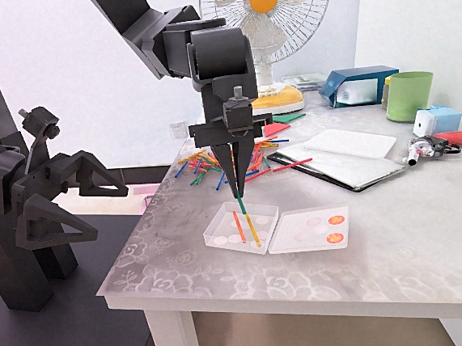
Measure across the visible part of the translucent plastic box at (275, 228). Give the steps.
Physical size ~ 17.7 cm
Endpoints: (207, 228), (348, 228)
Size in the image = 348 - 207 = 141 px
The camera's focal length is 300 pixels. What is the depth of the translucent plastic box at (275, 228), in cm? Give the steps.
Distance from the camera = focal length * physical size / size in the image = 300 * 17.7 / 141 = 37.7 cm
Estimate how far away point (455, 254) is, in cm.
32.5
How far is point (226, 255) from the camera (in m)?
0.376
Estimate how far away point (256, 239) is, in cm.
38.5
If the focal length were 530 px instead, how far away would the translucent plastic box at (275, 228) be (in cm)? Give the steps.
Distance from the camera = focal length * physical size / size in the image = 530 * 17.7 / 141 = 66.5 cm
